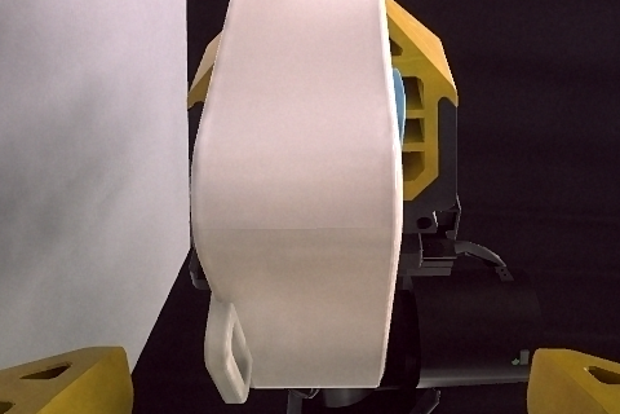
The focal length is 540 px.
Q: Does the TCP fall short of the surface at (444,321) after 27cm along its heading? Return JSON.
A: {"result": false}
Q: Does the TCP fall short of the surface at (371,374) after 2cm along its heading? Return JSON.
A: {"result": false}
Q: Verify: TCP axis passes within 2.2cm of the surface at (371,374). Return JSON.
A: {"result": true}
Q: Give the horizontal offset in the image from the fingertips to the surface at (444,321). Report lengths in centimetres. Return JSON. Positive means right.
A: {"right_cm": 5.2}
